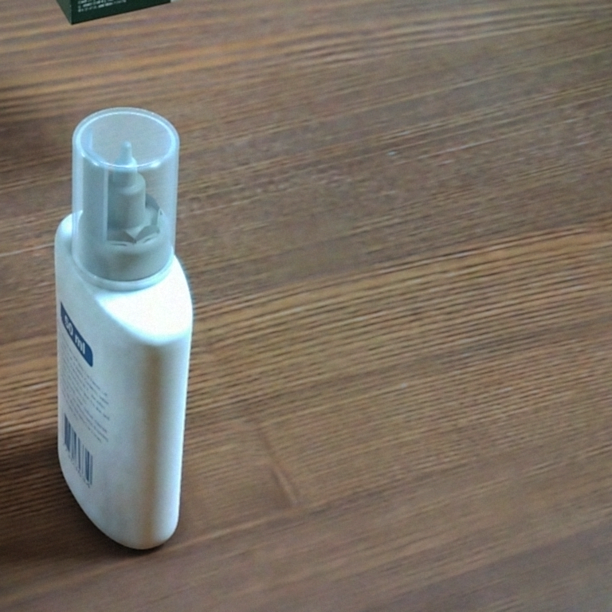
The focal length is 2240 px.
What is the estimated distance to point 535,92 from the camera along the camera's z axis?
0.90 meters

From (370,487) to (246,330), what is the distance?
0.08 metres

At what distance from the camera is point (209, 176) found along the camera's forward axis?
846 mm

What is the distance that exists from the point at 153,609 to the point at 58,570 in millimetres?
33

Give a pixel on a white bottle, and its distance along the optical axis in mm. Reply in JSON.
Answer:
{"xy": [115, 387], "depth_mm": 655}

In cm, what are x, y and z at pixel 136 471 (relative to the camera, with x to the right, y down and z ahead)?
(-5.1, 5.0, 67.4)

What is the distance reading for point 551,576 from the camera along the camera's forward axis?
27.80 inches

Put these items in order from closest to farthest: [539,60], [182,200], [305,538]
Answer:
1. [305,538]
2. [182,200]
3. [539,60]

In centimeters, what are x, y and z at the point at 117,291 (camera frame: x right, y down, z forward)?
(-5.4, -0.4, 64.5)

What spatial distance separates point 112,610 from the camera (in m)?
0.68

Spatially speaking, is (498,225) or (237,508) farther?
(498,225)

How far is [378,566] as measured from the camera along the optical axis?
2.309 feet

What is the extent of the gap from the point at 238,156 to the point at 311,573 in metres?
0.21

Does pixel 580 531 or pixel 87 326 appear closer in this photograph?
pixel 87 326

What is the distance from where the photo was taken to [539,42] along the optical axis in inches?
36.62

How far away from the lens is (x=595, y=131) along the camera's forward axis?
34.88 inches

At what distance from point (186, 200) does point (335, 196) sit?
5.6 cm

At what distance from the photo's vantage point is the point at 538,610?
2.281 ft
